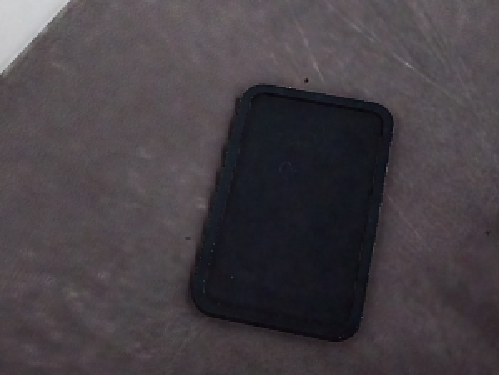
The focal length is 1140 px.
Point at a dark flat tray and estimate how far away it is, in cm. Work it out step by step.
Position in the image: (268, 264)
Opposite edges: (216, 194), (377, 226)
Span in pixels = √((377 - 216)² + (226 - 194)²) = 164 px
True span ≈ 16.4 cm
Distance = focal length × true span / span in pixels = 1140 × 16.4 / 164 = 114.0 cm
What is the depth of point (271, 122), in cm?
120.8
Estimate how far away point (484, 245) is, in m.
1.13
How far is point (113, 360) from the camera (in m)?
1.07
